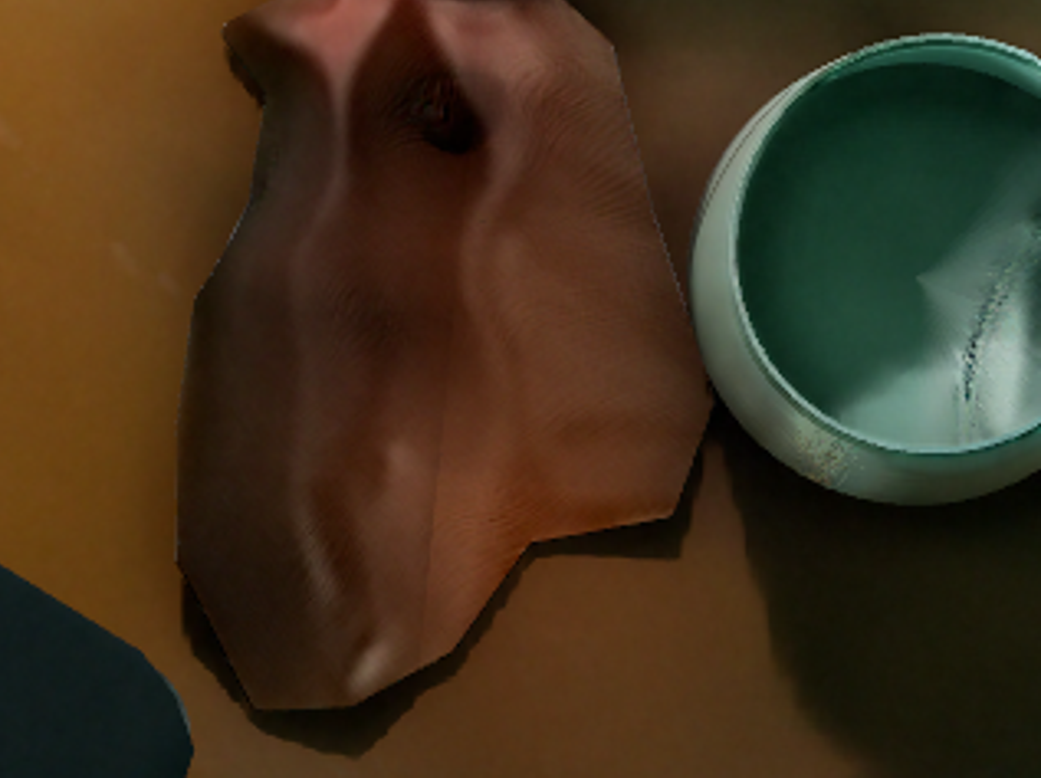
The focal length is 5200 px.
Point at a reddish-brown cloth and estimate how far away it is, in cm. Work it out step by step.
Location: (418, 313)
Edges: (187, 339), (696, 339)
Apparent size = 696 − 187 = 509 px
Actual size ≈ 6.9 cm
Distance from the camera = focal length × actual size ÷ apparent size = 5200 × 6.9 ÷ 509 = 70.5 cm
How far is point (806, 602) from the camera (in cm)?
70.5
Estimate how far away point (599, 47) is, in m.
0.705
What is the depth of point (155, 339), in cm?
71.3
